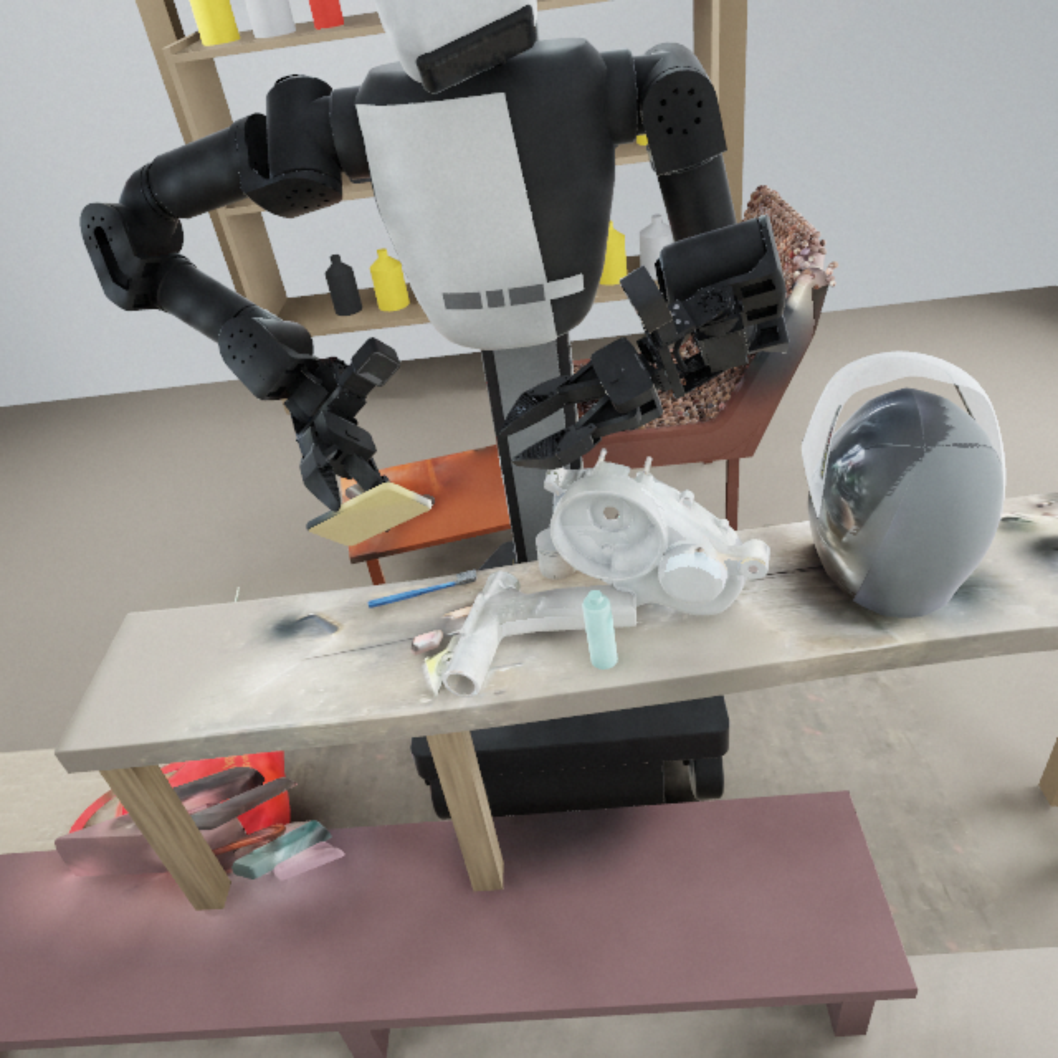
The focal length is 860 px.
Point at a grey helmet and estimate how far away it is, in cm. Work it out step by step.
Pixel: (868, 519)
Endpoints: (903, 352), (903, 617)
Apparent size = 617 - 352 = 265 px
Real size ≈ 35.8 cm
Distance = focal length · real size / apparent size = 860 · 35.8 / 265 = 116.2 cm
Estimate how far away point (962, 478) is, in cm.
103.5
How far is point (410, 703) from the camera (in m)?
1.15
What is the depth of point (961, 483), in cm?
103.5
